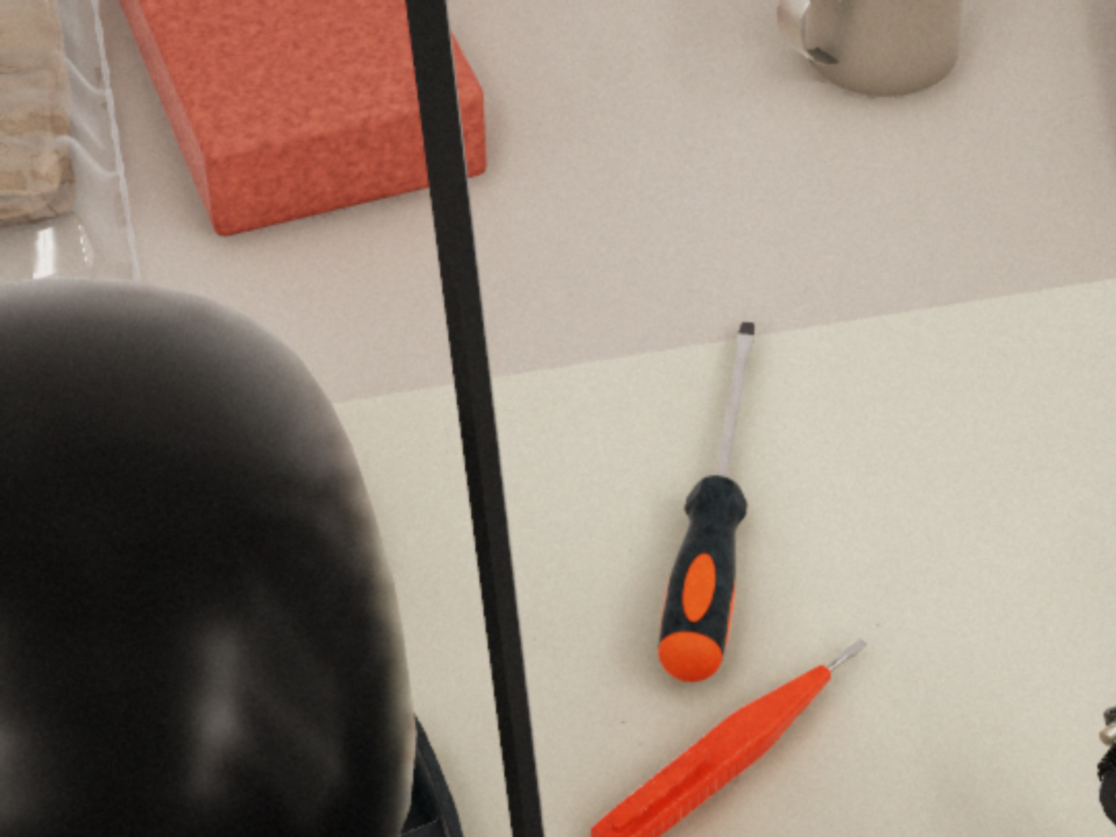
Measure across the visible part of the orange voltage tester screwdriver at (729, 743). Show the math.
True span ≈ 1.8 cm
Endpoints: (715, 726), (747, 766)
Span in the image = √((747 − 715)² + (766 − 726)²) = 51 px
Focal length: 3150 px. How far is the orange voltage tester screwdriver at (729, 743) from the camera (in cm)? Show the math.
Depth = focal length × true span / span in the image = 3150 × 1.8 / 51 = 111.2 cm
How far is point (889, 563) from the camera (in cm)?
113.0
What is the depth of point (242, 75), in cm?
124.7
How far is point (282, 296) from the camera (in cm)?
122.6
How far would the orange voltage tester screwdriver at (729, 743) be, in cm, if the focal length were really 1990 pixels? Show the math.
Depth = focal length × true span / span in the image = 1990 × 1.8 / 51 = 70.2 cm
